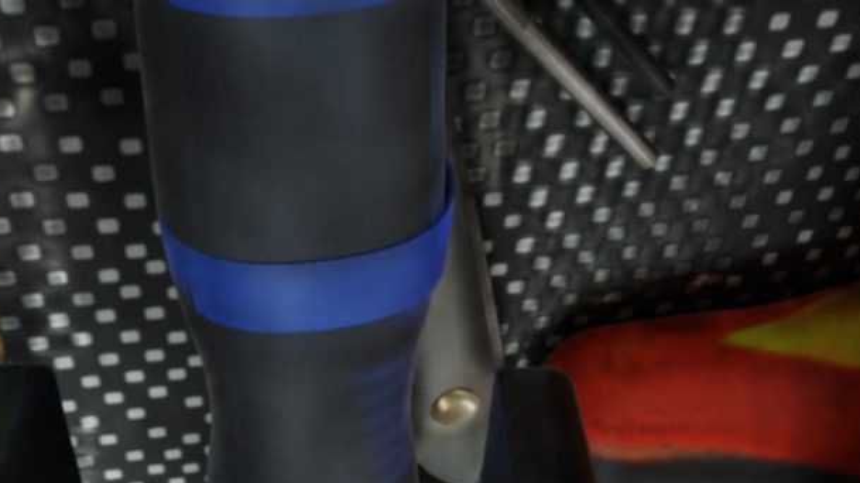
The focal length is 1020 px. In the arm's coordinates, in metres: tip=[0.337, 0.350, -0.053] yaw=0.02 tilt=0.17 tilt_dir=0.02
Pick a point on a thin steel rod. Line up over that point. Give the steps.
Thin steel rod: pixel (565, 69)
Going straight down, the gripper lands at: (263, 317)
Offset right in the image ≈ 0.046 m
Offset up in the image ≈ 0.012 m
Image right, in the arm's axes = (cos(yaw), sin(yaw)) = (cos(0.02), sin(0.02)) = (1.000, 0.020)
Image up, in the arm's axes = (-sin(yaw), cos(yaw)) = (-0.020, 1.000)
Move = offset right × image right + offset up × image up = 0.046 × (1.000, 0.020) + 0.012 × (-0.020, 1.000) = (0.046, 0.013) m
Target = tip + move = (0.337, 0.350) + (0.046, 0.013) = (0.383, 0.363) m
Length of the move = √(0.046² + 0.013²) = 0.048 m
Already lined up (within 0.02 m)? 0.048 ≥ 0.02, so no
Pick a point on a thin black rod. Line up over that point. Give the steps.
Thin black rod: pixel (603, 16)
Going straight down, the gripper lands at: (263, 317)
Offset right in the image ≈ 0.050 m
Offset up in the image ≈ 0.020 m
Image right, in the arm's axes = (cos(yaw), sin(yaw)) = (cos(0.02), sin(0.02)) = (1.000, 0.020)
Image up, in the arm's axes = (-sin(yaw), cos(yaw)) = (-0.020, 1.000)
Move = offset right × image right + offset up × image up = 0.050 × (1.000, 0.020) + 0.020 × (-0.020, 1.000) = (0.050, 0.021) m
Target = tip + move = (0.337, 0.350) + (0.050, 0.021) = (0.387, 0.371) m
Length of the move = √(0.050² + 0.021²) = 0.054 m
Already lined up (within 0.02 m)? 0.054 ≥ 0.02, so no
